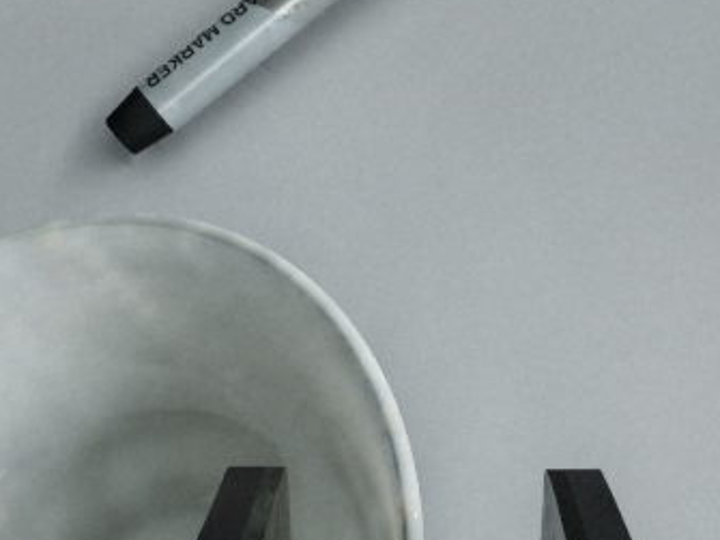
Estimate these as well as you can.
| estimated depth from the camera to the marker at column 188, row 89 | 249 millimetres |
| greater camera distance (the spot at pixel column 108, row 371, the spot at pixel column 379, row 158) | the spot at pixel column 379, row 158 |
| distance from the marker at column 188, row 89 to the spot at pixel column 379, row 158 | 56 millimetres |
